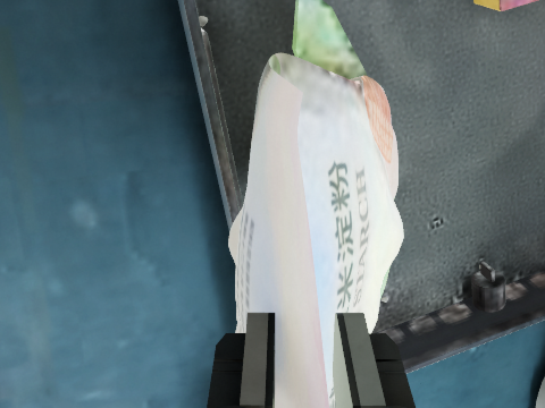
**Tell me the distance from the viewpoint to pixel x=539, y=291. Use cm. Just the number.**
42

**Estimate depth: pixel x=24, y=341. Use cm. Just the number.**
35

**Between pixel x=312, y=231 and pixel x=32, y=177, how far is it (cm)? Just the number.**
16

